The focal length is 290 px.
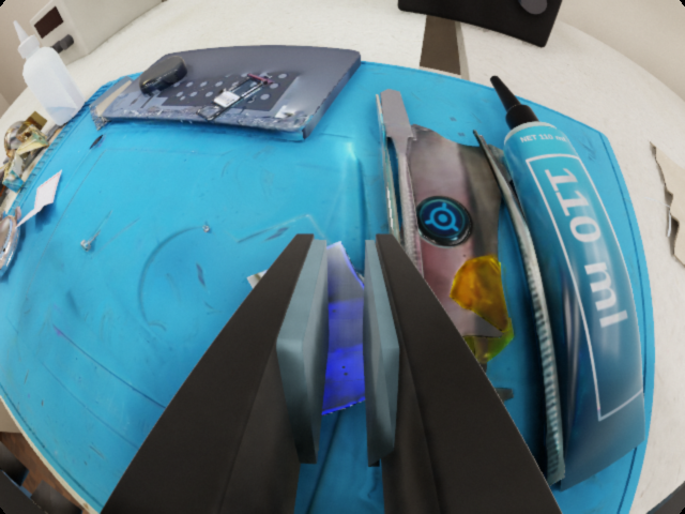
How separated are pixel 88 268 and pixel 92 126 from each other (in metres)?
0.129

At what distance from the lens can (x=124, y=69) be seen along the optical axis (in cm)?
18.6

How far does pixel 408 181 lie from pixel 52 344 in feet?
0.526

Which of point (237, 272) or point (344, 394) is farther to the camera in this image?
point (237, 272)

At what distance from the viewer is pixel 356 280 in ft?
0.249

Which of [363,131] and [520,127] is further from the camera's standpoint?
[363,131]

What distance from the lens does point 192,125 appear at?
0.119 meters

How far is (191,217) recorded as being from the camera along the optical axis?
9.9 centimetres

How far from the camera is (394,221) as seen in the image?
88 mm

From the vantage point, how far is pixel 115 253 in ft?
0.309

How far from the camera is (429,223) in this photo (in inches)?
3.50

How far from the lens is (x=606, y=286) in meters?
0.060

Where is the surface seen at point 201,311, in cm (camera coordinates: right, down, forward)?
(-4.4, 1.7, 8.4)

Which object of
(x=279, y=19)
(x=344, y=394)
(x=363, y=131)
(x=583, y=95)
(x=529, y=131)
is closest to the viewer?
(x=344, y=394)

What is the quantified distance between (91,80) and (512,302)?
40.4 cm

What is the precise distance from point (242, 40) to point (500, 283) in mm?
236

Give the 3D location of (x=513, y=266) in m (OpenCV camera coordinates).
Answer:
(0.057, 0.003, 0.086)
